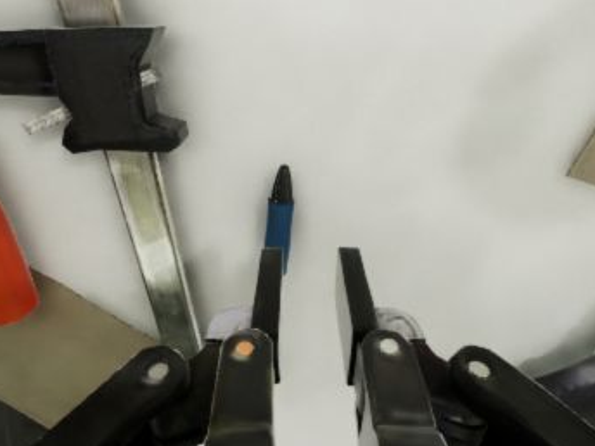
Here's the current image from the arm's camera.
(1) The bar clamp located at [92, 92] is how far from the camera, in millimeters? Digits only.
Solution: 127
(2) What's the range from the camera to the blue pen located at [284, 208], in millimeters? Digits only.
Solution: 158
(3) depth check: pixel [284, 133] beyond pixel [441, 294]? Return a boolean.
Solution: false
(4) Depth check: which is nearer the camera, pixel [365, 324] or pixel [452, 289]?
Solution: pixel [365, 324]
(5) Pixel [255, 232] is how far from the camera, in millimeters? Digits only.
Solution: 179
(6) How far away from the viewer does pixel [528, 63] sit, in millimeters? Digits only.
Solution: 139
